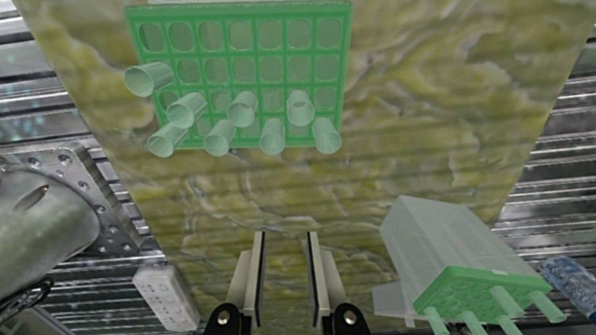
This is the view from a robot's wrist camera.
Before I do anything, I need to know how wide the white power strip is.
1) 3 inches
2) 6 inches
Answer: 1)
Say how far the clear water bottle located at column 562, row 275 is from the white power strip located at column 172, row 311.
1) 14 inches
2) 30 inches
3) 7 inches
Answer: 2)
